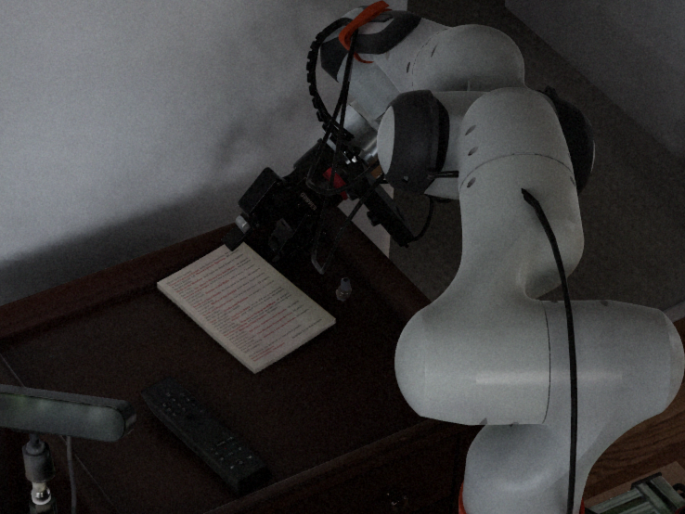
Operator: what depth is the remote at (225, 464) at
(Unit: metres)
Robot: 2.43 m
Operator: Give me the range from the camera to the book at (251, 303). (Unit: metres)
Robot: 2.65 m
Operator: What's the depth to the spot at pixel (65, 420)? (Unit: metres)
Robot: 1.84 m
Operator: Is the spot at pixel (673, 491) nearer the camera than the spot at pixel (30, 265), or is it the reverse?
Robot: The spot at pixel (673, 491)
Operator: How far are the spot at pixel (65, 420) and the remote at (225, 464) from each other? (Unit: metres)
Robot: 0.61 m
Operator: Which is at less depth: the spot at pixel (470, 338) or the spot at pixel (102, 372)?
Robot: The spot at pixel (470, 338)
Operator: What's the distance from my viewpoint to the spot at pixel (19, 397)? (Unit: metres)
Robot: 1.85 m
